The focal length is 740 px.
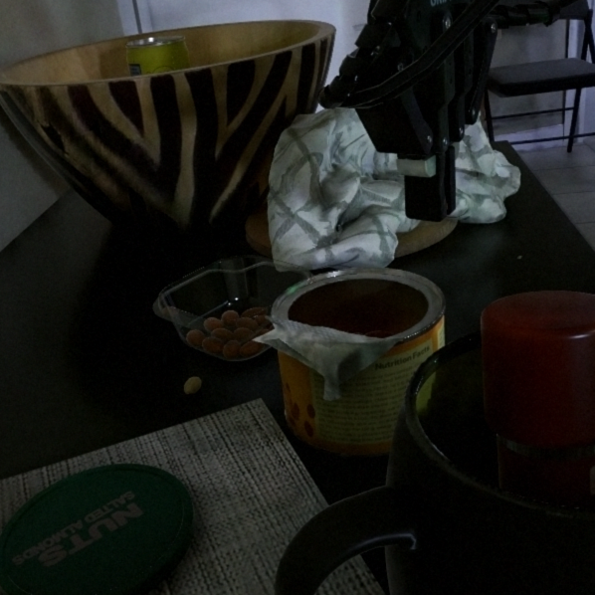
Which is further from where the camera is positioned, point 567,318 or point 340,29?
point 340,29

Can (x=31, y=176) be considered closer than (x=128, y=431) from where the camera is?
No

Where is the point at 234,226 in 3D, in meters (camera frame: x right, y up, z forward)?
(-0.058, 0.065, 0.671)

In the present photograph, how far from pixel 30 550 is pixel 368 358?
166 millimetres

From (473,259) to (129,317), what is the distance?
255 mm

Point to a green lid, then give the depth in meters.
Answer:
[95, 532], 0.319 meters

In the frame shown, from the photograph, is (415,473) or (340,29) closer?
(415,473)

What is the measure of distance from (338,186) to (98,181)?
0.206m

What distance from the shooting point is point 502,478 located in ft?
0.709

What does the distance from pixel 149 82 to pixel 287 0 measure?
0.881 m

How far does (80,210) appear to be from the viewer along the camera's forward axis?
2.514 feet

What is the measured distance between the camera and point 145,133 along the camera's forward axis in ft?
1.832

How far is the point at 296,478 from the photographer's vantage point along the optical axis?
346 mm

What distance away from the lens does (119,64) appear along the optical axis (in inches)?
30.79

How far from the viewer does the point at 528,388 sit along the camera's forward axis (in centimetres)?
19.4

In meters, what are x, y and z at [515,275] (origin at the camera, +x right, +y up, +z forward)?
(0.153, 0.016, 0.518)

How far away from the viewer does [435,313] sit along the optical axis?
354 mm

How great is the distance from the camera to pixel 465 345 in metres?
0.232
